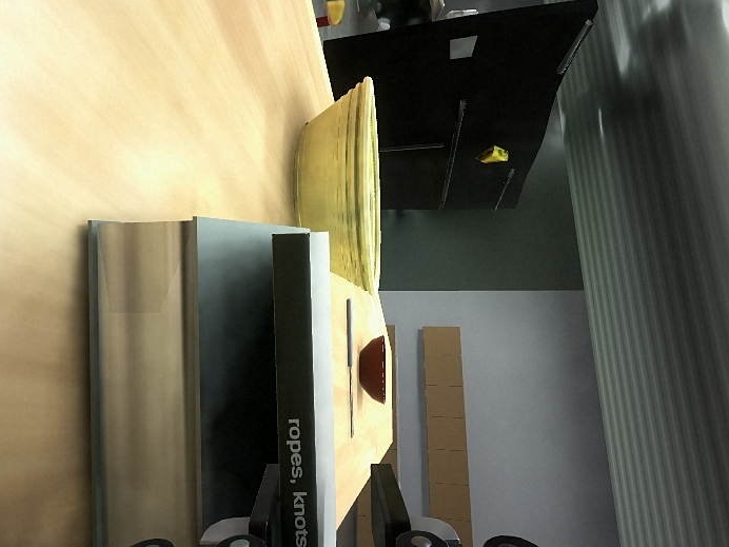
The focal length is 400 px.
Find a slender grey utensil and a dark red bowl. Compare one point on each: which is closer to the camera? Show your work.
Slender grey utensil: at (348, 324), depth ≈ 65.9 cm
Dark red bowl: at (369, 379), depth ≈ 79.2 cm
Compare the depths: 65.9 < 79.2
Answer: slender grey utensil
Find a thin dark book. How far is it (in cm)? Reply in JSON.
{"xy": [301, 357], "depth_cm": 10.6}
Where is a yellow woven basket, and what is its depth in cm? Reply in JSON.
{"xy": [348, 198], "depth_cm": 31.8}
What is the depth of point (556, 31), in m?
1.266
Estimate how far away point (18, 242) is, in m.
0.100
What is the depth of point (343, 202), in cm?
32.0
